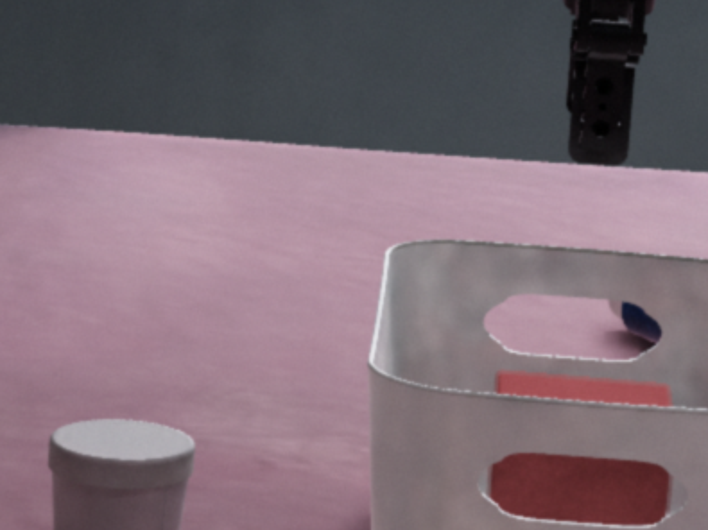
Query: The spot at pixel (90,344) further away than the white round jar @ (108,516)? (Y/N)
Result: Y.
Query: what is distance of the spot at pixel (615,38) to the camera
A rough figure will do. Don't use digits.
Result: One hundred twenty-six centimetres.
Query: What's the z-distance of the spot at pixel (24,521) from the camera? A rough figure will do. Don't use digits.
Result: One hundred forty-one centimetres.
